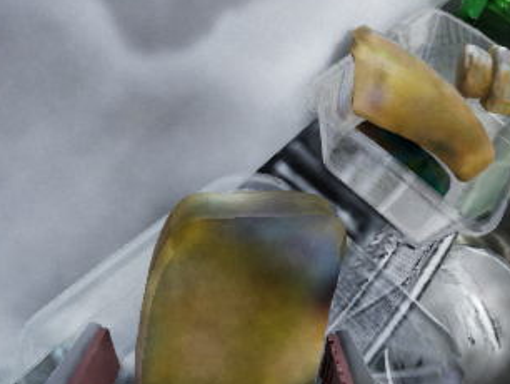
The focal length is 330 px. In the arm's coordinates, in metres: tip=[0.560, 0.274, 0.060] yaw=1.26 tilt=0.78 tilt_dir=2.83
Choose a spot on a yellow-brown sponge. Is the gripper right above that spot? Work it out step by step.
Yellow-brown sponge: at (399, 102)
Where the gripper would land: (219, 341)
Gap right in the image ≈ 0.086 m
Gap up in the image ≈ 0.103 m
Image right, in the arm's axes = (cos(yaw), sin(yaw)) = (cos(1.26), sin(1.26)) = (0.306, 0.952)
Image up, in the arm's axes = (-sin(yaw), cos(yaw)) = (-0.952, 0.306)
Move = gap right × image right + gap up × image up = 0.086 × (0.306, 0.952) + 0.103 × (-0.952, 0.306) = (-0.072, 0.113) m
Goal = tip + move = (0.560, 0.274) + (-0.072, 0.113) = (0.488, 0.387) m
Length of the move = √((-0.072)² + 0.113²) = 0.134 m
Lined up (within 0.02 m)? 0.134 ≥ 0.02, so no
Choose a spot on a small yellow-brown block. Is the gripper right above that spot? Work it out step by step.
Small yellow-brown block: at (500, 90)
Where the gripper would land: (219, 341)
Gap right in the image ≈ 0.167 m
Gap up in the image ≈ 0.122 m
Image right, in the arm's axes = (cos(yaw), sin(yaw)) = (cos(1.26), sin(1.26)) = (0.306, 0.952)
Image up, in the arm's axes = (-sin(yaw), cos(yaw)) = (-0.952, 0.306)
Move = gap right × image right + gap up × image up = 0.167 × (0.306, 0.952) + 0.122 × (-0.952, 0.306) = (-0.065, 0.196) m
Goal = tip + move = (0.560, 0.274) + (-0.065, 0.196) = (0.495, 0.470) m
Length of the move = √((-0.065)² + 0.196²) = 0.206 m
Lined up (within 0.02 m)? 0.206 ≥ 0.02, so no
